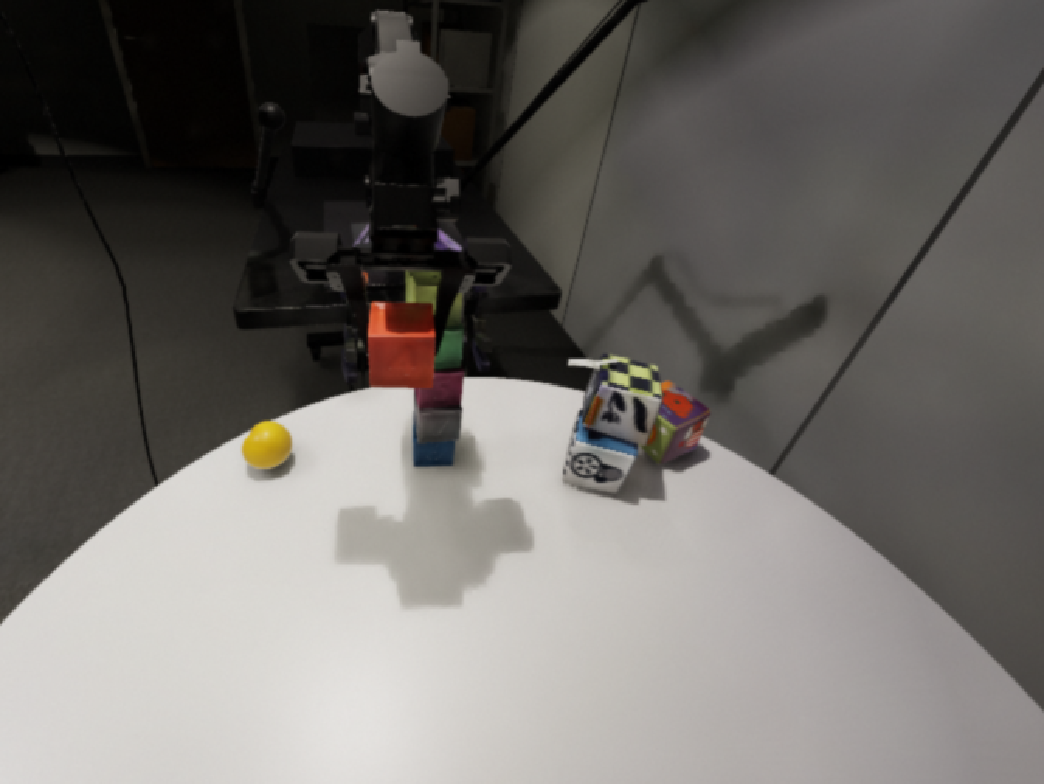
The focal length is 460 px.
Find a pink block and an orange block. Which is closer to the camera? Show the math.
Pink block: pixel (428, 398), depth ≈ 55.3 cm
Orange block: pixel (388, 328), depth ≈ 37.2 cm
Depths: 37.2 < 55.3
Closer to the camera: orange block
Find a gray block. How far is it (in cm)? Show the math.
Position in the image: (436, 424)
Edge pixels: (414, 417), (462, 417)
Size in pixels = 462 - 414 = 48 px
Real size ≈ 6.2 cm
Depth = focal length · real size / size in pixels = 460 · 6.2 / 48 = 59.4 cm
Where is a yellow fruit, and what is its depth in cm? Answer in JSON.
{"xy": [262, 452], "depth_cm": 56.3}
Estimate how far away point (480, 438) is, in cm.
67.0
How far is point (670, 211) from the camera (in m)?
1.53
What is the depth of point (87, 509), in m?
1.34
